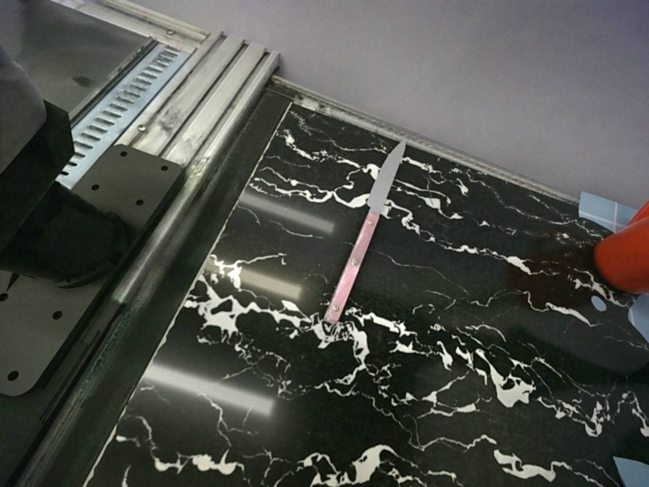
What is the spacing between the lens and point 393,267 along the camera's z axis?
23.7 centimetres

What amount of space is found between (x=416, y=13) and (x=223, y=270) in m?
0.323

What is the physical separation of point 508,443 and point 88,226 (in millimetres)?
356

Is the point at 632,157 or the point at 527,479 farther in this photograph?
the point at 632,157

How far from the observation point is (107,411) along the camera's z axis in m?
0.173

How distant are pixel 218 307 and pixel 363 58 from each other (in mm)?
333

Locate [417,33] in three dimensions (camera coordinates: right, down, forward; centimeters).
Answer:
(10.2, -23.1, 26.6)

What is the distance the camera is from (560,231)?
28.6cm

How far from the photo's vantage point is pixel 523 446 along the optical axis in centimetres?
19.7

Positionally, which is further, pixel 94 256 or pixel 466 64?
pixel 466 64

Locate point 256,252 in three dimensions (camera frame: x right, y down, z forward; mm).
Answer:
(-62, 8, 221)

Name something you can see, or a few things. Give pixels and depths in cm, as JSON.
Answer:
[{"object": "knife", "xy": [331, 314], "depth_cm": 20.3}]

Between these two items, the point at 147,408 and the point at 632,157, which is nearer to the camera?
the point at 147,408

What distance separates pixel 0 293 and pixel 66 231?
85 mm

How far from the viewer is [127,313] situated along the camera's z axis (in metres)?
0.197

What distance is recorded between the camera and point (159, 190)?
219mm

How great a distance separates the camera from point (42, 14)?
0.914 feet

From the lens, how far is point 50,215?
14.2cm
